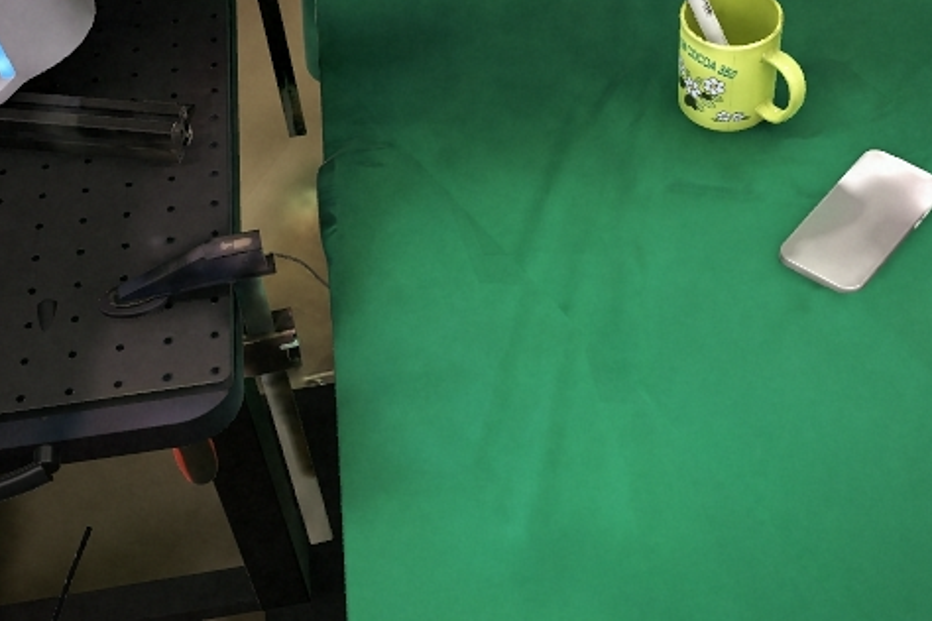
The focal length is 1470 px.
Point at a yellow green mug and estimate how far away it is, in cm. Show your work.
Location: (754, 26)
Endpoints: (680, 56), (787, 56)
Apparent size = 787 - 680 = 107 px
Physical size ≈ 9.0 cm
Distance from the camera = focal length * physical size / apparent size = 1470 * 9.0 / 107 = 123.6 cm
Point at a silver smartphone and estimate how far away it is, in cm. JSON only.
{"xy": [832, 254], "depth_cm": 115.7}
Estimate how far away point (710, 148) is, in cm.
124.9
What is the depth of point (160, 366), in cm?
92.6
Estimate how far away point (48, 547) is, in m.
1.867
